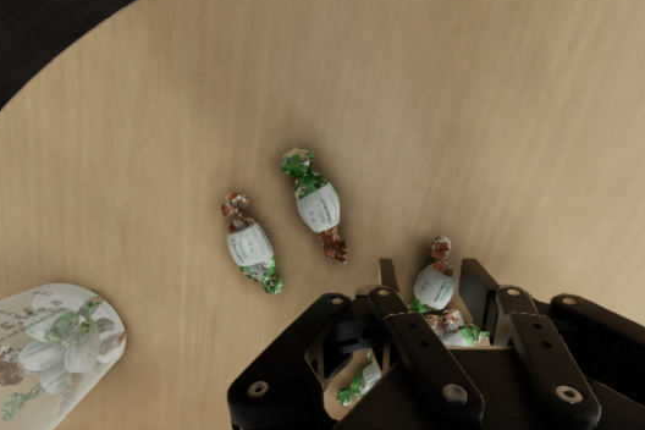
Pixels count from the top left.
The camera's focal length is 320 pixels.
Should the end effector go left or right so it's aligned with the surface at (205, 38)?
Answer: left
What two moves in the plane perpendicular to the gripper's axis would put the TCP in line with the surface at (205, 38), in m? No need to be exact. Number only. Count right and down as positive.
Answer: [-0.11, -0.11]
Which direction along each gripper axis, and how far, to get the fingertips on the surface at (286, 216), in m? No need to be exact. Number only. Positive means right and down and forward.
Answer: [-0.08, -0.03, 0.01]
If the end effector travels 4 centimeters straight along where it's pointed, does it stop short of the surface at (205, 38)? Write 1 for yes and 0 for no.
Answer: 0
